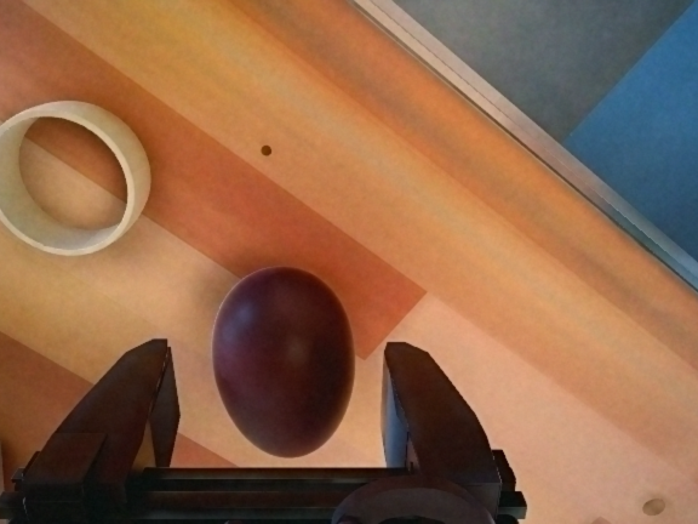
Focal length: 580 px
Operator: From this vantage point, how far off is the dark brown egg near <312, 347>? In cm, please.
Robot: 13.9 cm.
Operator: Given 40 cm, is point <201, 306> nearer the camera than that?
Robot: Yes.
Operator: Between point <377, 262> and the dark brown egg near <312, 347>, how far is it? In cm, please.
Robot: 4.1 cm.
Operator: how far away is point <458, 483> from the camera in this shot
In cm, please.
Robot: 10.3 cm.
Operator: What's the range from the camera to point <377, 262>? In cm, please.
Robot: 17.1 cm.
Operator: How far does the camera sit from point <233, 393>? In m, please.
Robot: 0.144 m.
